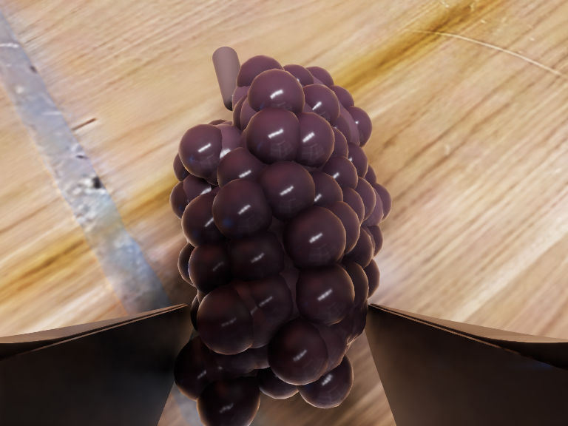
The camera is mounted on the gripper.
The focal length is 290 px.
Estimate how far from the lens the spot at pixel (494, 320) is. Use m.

Its depth is about 0.135 meters.

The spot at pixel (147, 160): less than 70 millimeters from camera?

No

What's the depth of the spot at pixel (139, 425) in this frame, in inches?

Estimated at 3.0 inches.

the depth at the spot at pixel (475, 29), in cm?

The camera is 17.5 centimeters from the spot at pixel (475, 29).

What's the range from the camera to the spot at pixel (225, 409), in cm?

8.2 centimeters from the camera.

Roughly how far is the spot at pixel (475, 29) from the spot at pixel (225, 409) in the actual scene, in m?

0.233 meters or so.

